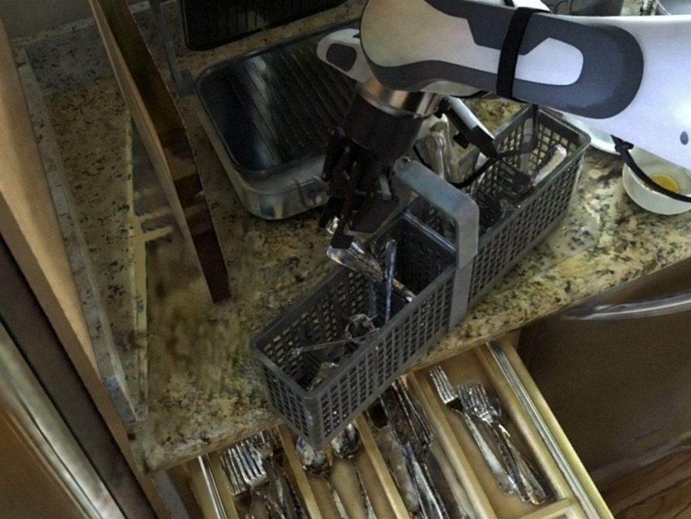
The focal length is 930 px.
Using depth, how far is the surface at column 561, row 130 from the silver utensil at pixel column 341, row 258?

Approx. 341 mm.

Report the point-to-point distance between the surface at column 597, row 508 and the surface at column 407, row 13.

Approx. 664 mm.

Range to the surface at column 91, row 62?

Approx. 1394 mm.

How far off is the surface at column 407, row 13 from whoever took this picture?

Approx. 710 mm.

Given the surface at column 5, row 297 and the silver utensil at pixel column 341, row 258, return the one closer to the camera.

The surface at column 5, row 297.

What's the depth to the surface at column 435, row 354?

Approx. 1138 mm.

Quick check: how far is the surface at column 5, row 297 from the surface at column 435, row 354?

Approx. 571 mm.

Could you work out the distance between the surface at column 91, row 62 and the surface at column 402, row 303?

Approx. 658 mm.

